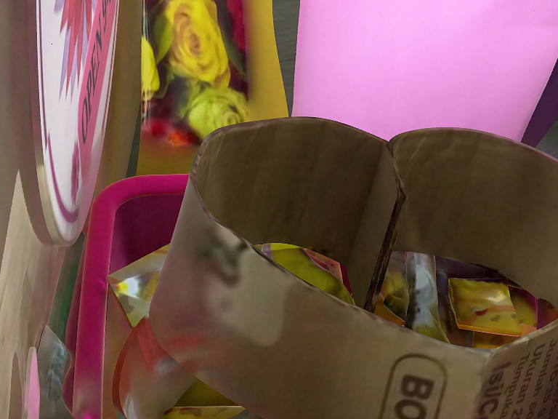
- depth reading for the wrapped snack pack near column 476, row 305 (centimetres): 96.2
- the oval flower sign near column 80, row 96 depth from viewpoint (centimetres): 90.4
- the oval flower sign near column 80, row 96 distance from the spot at pixel column 152, row 17 (centimetres): 18.9
